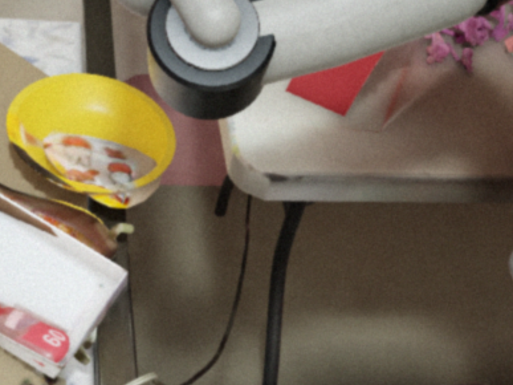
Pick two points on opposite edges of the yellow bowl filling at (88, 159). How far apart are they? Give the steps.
Real size ≈ 12.7 cm
Edges: (43, 150), (148, 173)
Apparent size = √((148 − 43)² + (173 − 150)²) = 107 px
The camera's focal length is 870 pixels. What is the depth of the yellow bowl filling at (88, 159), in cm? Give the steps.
Distance = focal length × real size ÷ apparent size = 870 × 12.7 ÷ 107 = 103.3 cm
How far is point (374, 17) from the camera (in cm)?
59.1
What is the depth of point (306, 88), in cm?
100.6
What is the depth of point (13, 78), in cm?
118.2
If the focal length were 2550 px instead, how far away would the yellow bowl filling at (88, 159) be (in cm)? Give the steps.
Distance = focal length × real size ÷ apparent size = 2550 × 12.7 ÷ 107 = 302.7 cm
